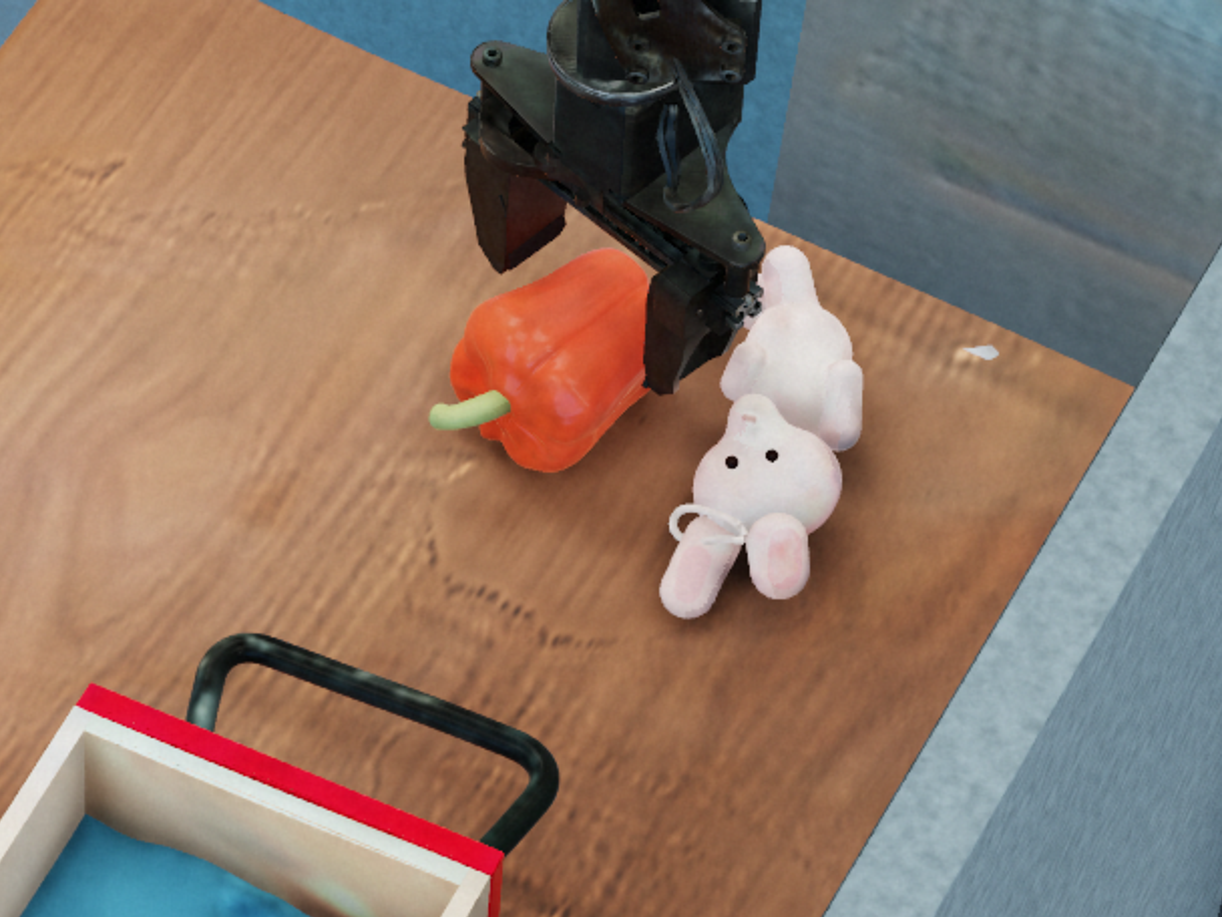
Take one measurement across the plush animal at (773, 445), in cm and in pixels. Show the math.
Physical size ≈ 3.3 cm
Edges: (725, 428), (840, 469)
Size in the image = √((840 − 725)² + (469 − 428)²) = 122 px
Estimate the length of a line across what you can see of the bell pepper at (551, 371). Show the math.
Physical size ≈ 6.3 cm
Edges: (513, 460), (604, 249)
Size in the image = √((604 − 513)² + (460 − 249)²) = 230 px
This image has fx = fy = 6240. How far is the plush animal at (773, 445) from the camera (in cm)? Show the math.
Depth = focal length × physical size / size in the image = 6240 × 3.3 / 122 = 168.8 cm
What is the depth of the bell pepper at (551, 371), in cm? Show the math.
Depth = focal length × physical size / size in the image = 6240 × 6.3 / 230 = 170.9 cm
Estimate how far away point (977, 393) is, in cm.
173.9
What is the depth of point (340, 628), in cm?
167.7
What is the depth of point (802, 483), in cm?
168.1
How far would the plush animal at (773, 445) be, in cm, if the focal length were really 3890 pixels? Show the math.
Depth = focal length × physical size / size in the image = 3890 × 3.3 / 122 = 105.2 cm
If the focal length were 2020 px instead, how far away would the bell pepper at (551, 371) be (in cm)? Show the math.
Depth = focal length × physical size / size in the image = 2020 × 6.3 / 230 = 55.3 cm
